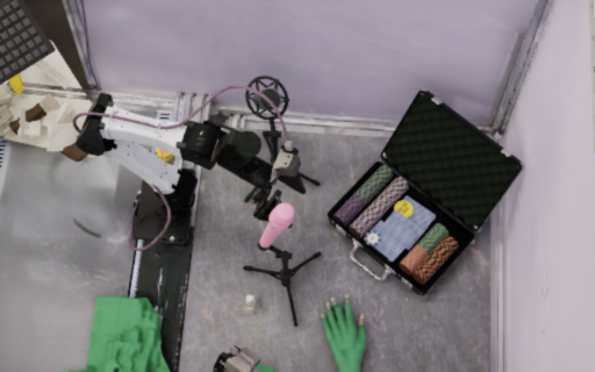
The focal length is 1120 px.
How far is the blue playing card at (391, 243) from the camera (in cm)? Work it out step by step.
Actual span ~ 8.8 cm
Edges: (382, 254), (406, 227)
Span in pixels = sqrt((406 - 382)**2 + (254 - 227)**2) = 36 px
Depth = focal length * actual span / span in pixels = 1120 * 8.8 / 36 = 273.8 cm
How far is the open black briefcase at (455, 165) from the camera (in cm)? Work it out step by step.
Actual span ~ 30.1 cm
Edges: (399, 122), (500, 199)
Span in pixels = sqrt((500 - 399)**2 + (199 - 122)**2) = 127 px
Depth = focal length * actual span / span in pixels = 1120 * 30.1 / 127 = 265.4 cm
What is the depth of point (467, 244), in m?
2.63
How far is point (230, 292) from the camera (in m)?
2.61
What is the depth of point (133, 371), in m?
2.48
